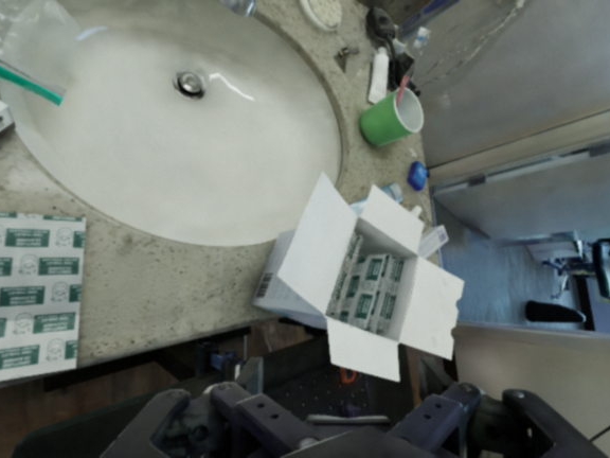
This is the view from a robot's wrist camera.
> Which one's further back, the blue floss case @ (418, 171) or the tablet strip @ (12, 288)?
the blue floss case
> Could you work out the distance between the white box @ (304, 260) and the white tube @ (381, 76)? Report lengths in cm.
47.7 cm
> Which has the larger depth value, the white box @ (304, 260) or the white tube @ (381, 76)?
the white tube
